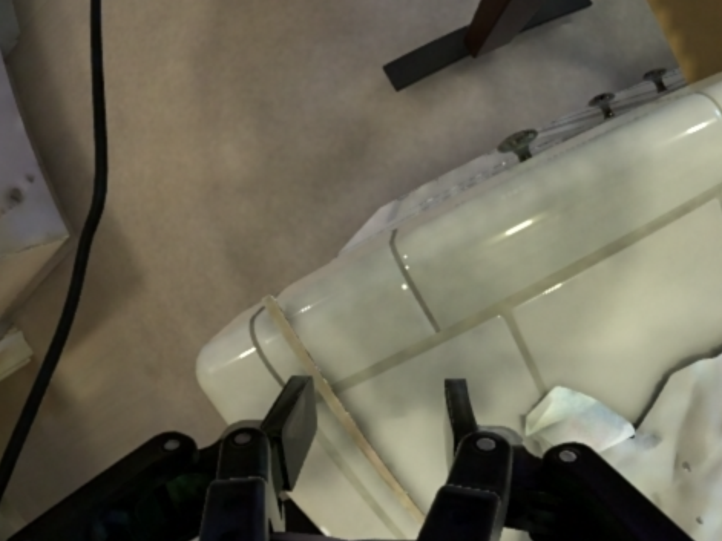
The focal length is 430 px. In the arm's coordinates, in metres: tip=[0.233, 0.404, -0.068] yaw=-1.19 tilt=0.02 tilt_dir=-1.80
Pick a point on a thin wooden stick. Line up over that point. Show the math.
Thin wooden stick: at (377, 466)
Where the gripper would land: (382, 365)
Offset right in the image ≈ -0.003 m
Offset up in the image ≈ -0.048 m
Image right, in the arm's axes = (cos(yaw), sin(yaw)) = (cos(-1.19), sin(-1.19)) = (0.372, -0.928)
Image up, in the arm's axes = (-sin(yaw), cos(yaw)) = (0.928, 0.372)
Move = offset right × image right + offset up × image up = -0.003 × (0.372, -0.928) + (-0.048) × (0.928, 0.372) = (-0.046, -0.015) m
Target = tip + move = (0.233, 0.404) + (-0.046, -0.015) = (0.187, 0.389) m
Distance to move = √((-0.046)² + (-0.015)²) = 0.048 m
Lined up before the move (within 0.02 m)? 0.048 ≥ 0.02, so no
